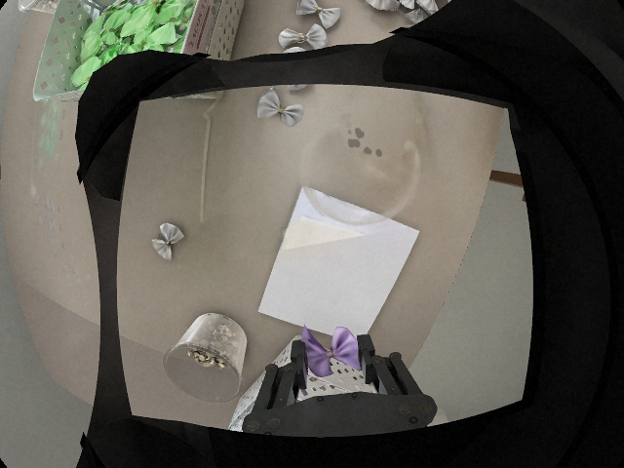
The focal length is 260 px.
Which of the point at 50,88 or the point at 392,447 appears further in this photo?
the point at 50,88

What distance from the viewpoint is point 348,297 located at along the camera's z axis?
0.947 ft

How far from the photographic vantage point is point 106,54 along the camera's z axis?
15.9 cm

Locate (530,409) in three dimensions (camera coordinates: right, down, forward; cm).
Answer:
(1.4, 1.1, 1.0)

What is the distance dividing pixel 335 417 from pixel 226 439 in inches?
4.22

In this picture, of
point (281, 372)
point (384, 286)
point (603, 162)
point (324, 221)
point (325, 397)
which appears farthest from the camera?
point (384, 286)

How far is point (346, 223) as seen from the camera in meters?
0.26

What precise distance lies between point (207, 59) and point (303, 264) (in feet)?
0.88

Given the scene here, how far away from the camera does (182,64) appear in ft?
0.04

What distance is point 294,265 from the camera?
27.7 cm

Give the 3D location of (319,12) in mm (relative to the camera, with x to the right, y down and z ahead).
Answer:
(7, -220, 198)

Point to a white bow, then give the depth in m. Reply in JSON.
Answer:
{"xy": [291, 36], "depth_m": 0.207}

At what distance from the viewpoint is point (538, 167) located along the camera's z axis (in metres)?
0.01

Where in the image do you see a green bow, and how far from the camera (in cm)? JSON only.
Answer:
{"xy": [170, 36], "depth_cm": 16.0}

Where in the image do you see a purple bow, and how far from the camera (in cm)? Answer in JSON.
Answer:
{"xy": [339, 349], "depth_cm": 16.2}

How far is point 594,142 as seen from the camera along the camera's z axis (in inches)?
0.36

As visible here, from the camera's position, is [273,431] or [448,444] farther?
[273,431]

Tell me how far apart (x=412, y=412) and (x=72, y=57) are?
15.88 inches

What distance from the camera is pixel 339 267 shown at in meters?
0.28

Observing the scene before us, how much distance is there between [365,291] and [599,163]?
289mm
